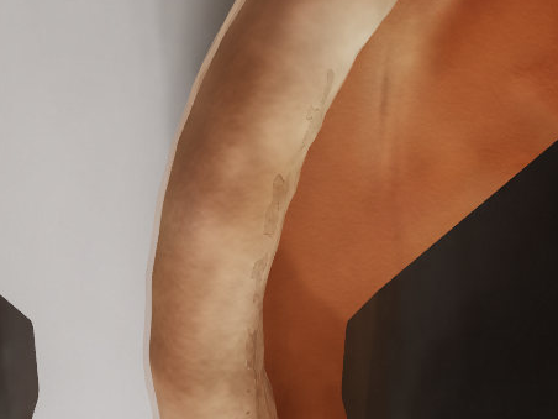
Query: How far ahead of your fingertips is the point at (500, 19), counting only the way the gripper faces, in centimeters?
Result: 6.3cm.
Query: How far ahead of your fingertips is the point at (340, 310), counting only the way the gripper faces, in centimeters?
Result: 5.5cm.
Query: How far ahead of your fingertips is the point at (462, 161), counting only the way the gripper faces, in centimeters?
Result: 6.1cm.
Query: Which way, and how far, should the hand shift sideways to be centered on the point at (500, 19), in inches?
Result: 2.3in right.
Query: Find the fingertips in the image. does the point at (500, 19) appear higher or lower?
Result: Higher.
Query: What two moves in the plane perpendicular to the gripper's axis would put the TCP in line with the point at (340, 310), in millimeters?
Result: 31mm right, 27mm down.
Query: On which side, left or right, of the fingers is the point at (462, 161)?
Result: Right.
